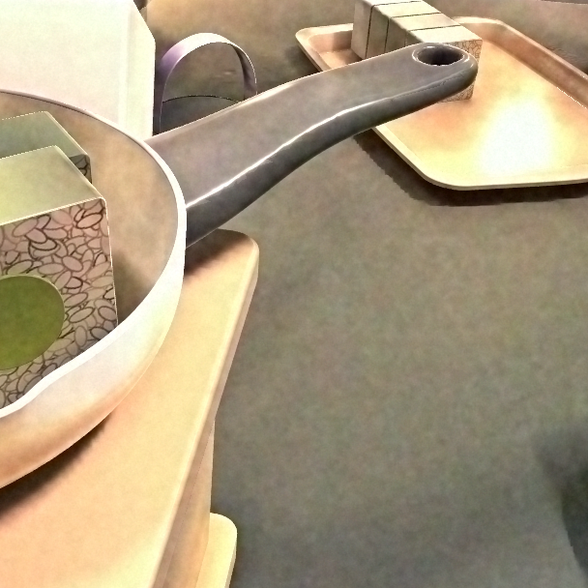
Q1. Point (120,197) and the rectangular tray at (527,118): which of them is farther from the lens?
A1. The rectangular tray at (527,118)

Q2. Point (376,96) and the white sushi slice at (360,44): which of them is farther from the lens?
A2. The white sushi slice at (360,44)

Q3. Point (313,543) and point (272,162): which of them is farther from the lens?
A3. Point (313,543)

